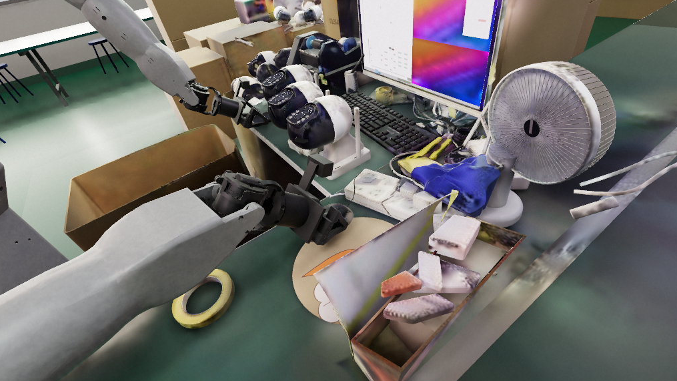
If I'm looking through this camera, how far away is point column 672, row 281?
46.0 cm
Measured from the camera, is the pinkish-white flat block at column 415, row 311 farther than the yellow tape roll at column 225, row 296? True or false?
false
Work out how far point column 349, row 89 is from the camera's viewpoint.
109.6 cm
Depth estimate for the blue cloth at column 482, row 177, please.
51.1 cm
